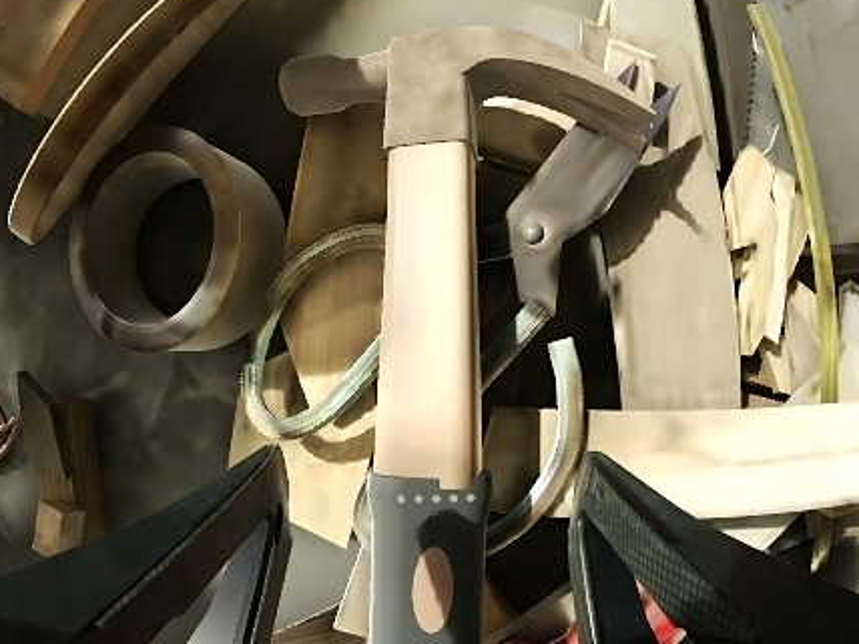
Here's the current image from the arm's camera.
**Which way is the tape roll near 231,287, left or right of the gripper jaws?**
left

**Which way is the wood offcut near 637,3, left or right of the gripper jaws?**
right

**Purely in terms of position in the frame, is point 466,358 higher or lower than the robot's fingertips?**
higher

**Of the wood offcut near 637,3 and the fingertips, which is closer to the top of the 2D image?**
the wood offcut near 637,3

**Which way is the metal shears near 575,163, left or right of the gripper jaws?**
right

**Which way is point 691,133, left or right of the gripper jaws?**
right

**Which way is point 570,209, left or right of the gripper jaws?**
right

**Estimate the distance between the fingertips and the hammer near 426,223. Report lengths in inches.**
3.3

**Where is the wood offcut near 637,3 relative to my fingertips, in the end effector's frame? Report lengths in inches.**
4.2 right, 4.9 up, 6.8 forward

